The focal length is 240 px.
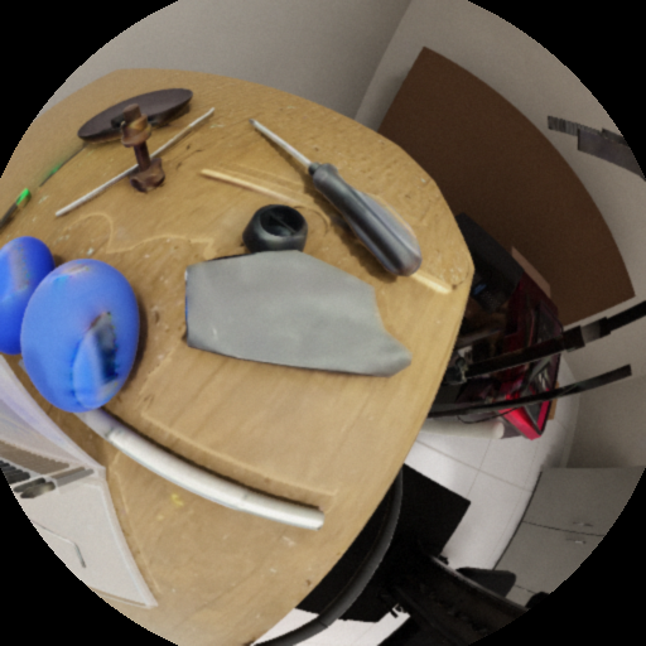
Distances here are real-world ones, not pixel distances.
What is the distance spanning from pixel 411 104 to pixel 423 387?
3.618ft

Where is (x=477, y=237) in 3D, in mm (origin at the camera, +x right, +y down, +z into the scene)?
(424, -234, 548)

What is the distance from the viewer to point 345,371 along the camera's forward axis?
83 millimetres

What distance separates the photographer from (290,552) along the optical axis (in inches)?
2.37

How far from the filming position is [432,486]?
1.597ft

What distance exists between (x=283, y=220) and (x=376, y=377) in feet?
0.235

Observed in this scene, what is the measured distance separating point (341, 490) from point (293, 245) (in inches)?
3.51

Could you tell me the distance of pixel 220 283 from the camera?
2.97 inches

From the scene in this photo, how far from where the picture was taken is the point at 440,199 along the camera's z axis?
0.458 ft

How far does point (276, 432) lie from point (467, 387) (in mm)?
817

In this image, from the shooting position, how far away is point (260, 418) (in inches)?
2.92

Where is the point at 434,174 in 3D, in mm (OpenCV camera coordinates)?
(491, -652, 857)

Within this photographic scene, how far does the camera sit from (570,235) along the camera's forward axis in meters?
0.588

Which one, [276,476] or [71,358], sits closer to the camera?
[71,358]

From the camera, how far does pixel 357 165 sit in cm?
12.6

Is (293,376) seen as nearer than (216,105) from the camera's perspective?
Yes

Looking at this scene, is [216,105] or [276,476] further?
[216,105]
